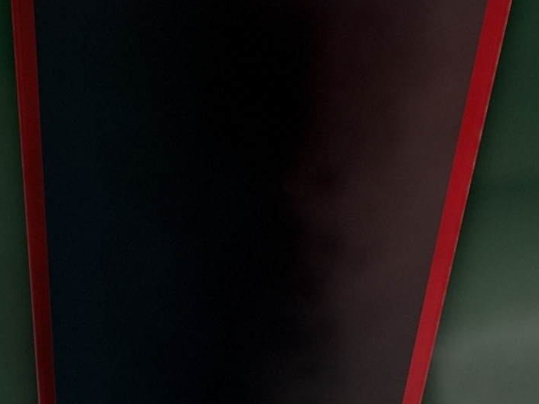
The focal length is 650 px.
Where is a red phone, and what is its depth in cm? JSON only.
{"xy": [233, 304], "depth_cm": 13.0}
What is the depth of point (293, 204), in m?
0.121
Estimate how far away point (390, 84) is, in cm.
11.1
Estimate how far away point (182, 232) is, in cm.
12.4
